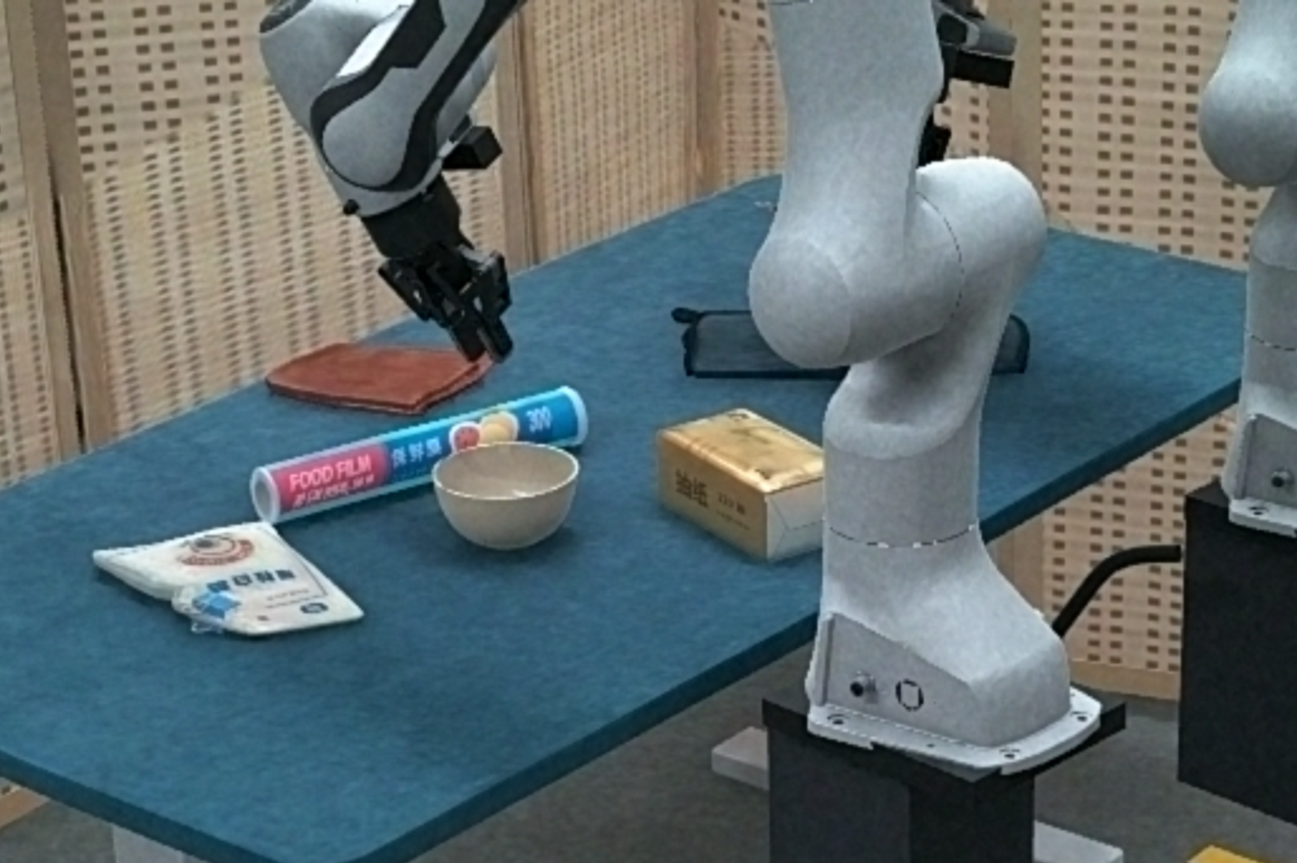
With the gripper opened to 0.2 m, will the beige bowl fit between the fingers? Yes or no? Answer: Yes.
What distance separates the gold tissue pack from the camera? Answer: 3.04 m.
